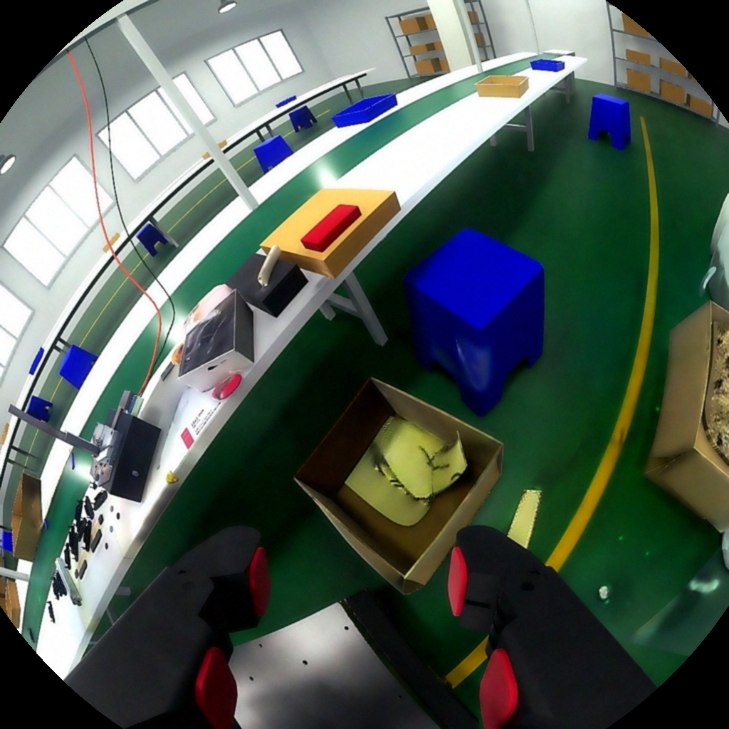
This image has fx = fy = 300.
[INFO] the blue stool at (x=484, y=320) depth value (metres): 0.65
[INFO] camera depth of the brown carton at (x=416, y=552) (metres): 0.82
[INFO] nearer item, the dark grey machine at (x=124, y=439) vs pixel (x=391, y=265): dark grey machine at (x=124, y=439)
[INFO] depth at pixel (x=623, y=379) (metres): 0.82
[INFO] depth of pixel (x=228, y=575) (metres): 0.10
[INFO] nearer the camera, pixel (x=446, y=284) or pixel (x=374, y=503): pixel (x=446, y=284)
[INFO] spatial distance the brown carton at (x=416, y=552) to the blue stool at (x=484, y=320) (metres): 0.73
